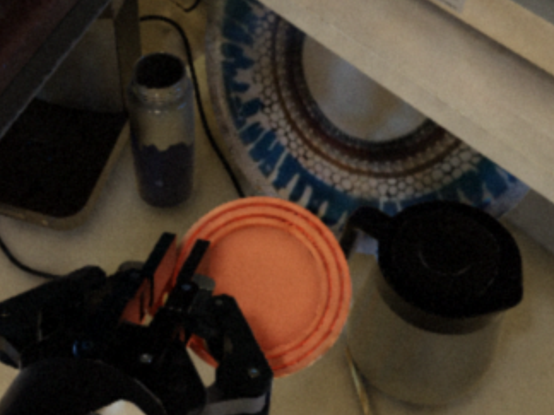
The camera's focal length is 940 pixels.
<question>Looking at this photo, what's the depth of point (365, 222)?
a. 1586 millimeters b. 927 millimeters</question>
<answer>b</answer>
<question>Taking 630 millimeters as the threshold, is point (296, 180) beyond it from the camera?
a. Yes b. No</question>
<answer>a</answer>
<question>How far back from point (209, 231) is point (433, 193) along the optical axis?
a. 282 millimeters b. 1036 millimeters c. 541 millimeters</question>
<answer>c</answer>
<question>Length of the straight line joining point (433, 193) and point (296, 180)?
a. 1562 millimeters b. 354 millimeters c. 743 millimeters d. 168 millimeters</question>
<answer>d</answer>
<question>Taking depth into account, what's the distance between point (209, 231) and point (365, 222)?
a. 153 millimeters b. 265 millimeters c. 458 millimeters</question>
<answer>c</answer>
